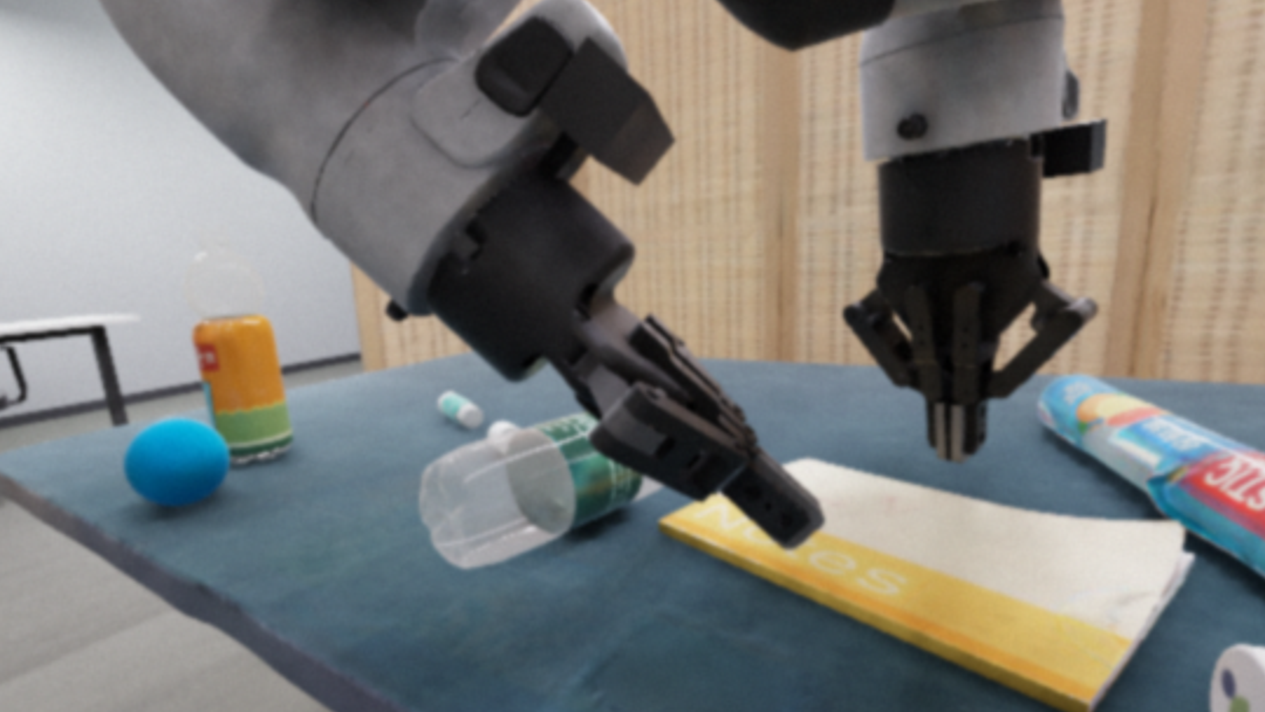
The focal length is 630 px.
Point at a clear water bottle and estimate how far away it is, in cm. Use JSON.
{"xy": [497, 481], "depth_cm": 31.9}
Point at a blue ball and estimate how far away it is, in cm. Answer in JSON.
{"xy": [172, 469], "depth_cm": 43.7}
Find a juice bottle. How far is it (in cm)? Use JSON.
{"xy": [223, 333], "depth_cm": 52.3}
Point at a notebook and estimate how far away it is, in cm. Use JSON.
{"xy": [1043, 584], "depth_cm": 27.3}
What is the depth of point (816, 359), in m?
1.100
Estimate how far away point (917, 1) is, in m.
0.218
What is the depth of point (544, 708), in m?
0.230
